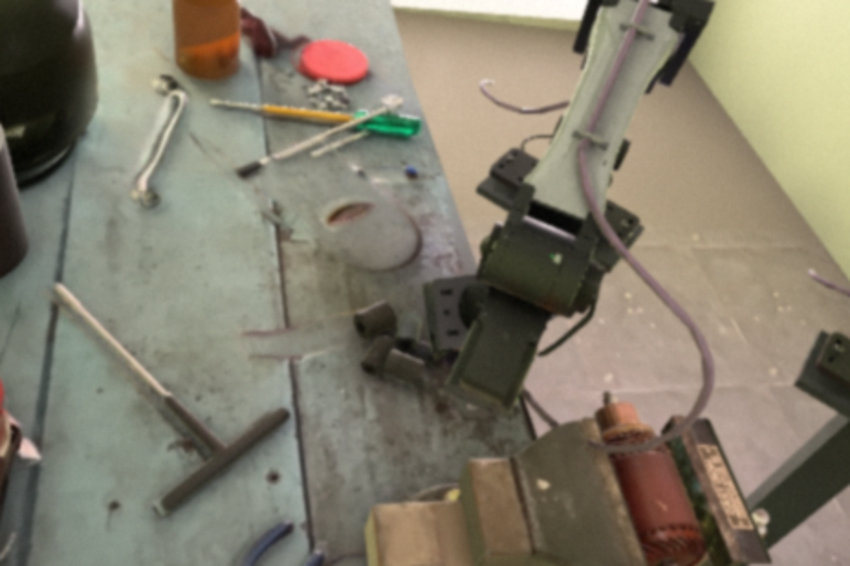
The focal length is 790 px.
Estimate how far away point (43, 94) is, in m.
0.871
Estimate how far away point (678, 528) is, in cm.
59.7
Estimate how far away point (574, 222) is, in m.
0.569
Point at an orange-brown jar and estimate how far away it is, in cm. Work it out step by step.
Location: (204, 35)
Edges: (172, 22), (239, 22)
Apparent span = 239 - 172 = 67 px
Actual span ~ 9.3 cm
Distance from the camera = focal length * actual span / apparent span = 790 * 9.3 / 67 = 109.7 cm
